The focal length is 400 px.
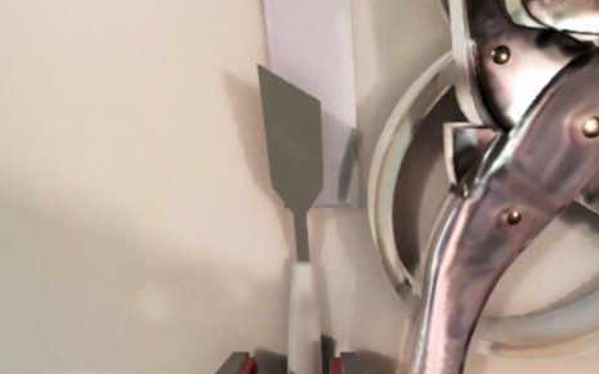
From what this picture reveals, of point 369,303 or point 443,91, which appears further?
point 369,303

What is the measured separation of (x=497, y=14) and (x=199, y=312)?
108 millimetres

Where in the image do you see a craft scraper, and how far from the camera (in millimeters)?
(298, 167), 96 millimeters

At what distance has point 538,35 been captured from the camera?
0.248 feet

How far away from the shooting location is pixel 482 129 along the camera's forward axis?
3.32 inches

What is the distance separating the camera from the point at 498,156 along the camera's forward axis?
7.9cm

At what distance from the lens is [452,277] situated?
0.283ft

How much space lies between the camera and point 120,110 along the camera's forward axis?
4.24 inches

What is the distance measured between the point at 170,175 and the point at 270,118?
0.037 metres

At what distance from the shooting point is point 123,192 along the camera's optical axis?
0.372 feet

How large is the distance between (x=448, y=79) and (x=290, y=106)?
3.5 centimetres

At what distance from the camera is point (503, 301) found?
0.380 ft

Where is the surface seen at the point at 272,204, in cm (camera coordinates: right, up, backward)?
(-0.7, -0.5, -11.2)

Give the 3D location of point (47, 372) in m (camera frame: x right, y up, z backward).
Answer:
(-0.081, -0.060, -0.130)

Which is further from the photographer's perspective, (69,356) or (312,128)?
(69,356)

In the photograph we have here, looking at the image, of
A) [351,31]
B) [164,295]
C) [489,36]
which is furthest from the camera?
[164,295]

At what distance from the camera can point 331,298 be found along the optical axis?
118 mm

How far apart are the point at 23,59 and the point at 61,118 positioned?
0.63 inches
